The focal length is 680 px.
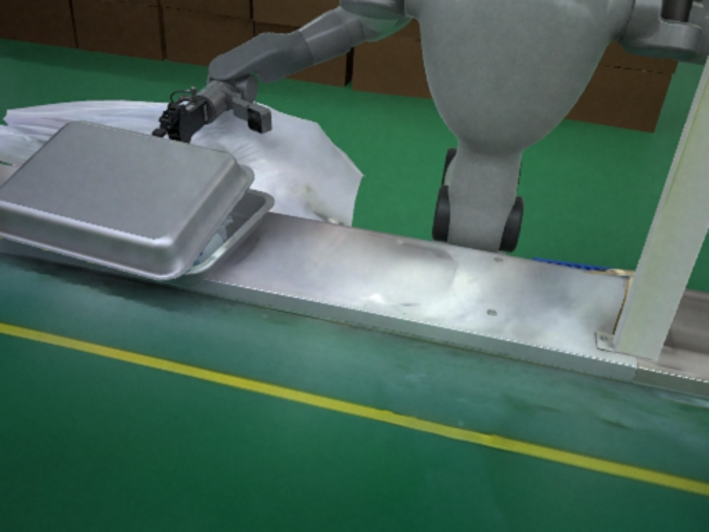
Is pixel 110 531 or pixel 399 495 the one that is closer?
pixel 110 531

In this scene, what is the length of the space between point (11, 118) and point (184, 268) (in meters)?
0.76

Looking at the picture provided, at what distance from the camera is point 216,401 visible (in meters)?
0.85

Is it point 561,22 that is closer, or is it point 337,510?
point 337,510

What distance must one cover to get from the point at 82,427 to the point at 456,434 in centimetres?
44.5

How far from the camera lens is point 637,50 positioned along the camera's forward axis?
1.01 metres

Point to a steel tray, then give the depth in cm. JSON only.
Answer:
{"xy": [151, 200], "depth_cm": 98.3}

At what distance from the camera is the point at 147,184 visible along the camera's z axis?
3.303 feet

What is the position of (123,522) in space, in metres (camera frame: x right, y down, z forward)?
(-0.236, 0.263, 0.696)

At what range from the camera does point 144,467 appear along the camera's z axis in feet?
2.48

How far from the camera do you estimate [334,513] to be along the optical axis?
723mm

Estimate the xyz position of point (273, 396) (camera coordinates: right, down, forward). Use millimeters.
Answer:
(-103, 166, 862)

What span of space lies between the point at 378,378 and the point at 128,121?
2.670 feet

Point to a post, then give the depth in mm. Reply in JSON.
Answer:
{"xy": [658, 273], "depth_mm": 866}

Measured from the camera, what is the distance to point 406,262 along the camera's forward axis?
3.607 feet

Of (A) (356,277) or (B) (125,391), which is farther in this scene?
(A) (356,277)

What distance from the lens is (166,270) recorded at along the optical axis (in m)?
0.94

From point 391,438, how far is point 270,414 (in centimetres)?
15.0

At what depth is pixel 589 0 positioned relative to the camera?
95.2 centimetres

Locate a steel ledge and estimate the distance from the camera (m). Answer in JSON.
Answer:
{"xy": [395, 269], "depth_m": 1.079}
